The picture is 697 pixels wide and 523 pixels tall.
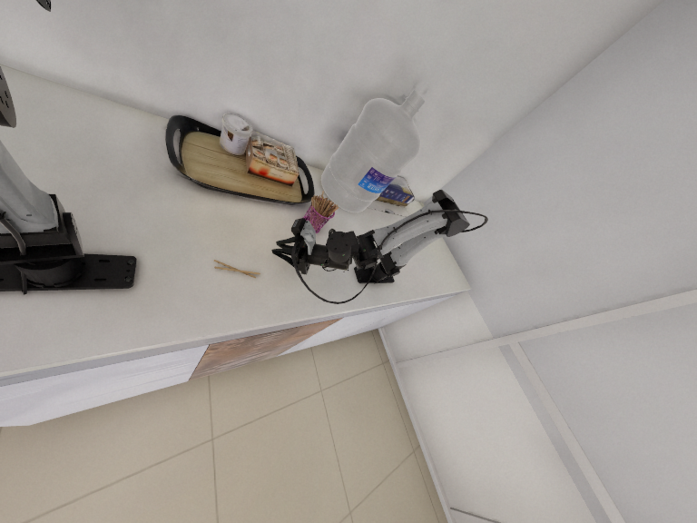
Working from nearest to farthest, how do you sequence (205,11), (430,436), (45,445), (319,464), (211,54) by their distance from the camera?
1. (205,11)
2. (211,54)
3. (45,445)
4. (319,464)
5. (430,436)

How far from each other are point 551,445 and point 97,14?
2.23m

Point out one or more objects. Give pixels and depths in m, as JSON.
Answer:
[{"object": "white jar", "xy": [233, 143], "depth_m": 0.729}, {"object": "clear water jug", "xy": [377, 137], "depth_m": 0.739}]

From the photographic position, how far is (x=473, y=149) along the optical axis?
1269 millimetres

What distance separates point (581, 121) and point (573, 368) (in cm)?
116.0

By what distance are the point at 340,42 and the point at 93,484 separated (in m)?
1.72

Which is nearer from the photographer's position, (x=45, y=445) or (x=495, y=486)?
(x=45, y=445)

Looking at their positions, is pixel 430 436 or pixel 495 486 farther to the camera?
pixel 430 436

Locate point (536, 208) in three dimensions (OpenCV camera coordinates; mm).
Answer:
(983, -277, 1132)

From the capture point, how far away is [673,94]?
2.714 feet

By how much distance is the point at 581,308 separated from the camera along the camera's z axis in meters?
1.01

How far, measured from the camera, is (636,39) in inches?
35.20

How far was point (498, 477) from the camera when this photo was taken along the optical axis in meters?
1.25

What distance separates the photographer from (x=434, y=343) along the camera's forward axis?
5.116 feet

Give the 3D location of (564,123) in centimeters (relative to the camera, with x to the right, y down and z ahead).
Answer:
(105.0, -67.0, 105.6)

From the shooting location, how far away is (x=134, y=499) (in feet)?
2.67

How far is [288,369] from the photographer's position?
134.2 centimetres

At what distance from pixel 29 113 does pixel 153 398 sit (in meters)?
1.07
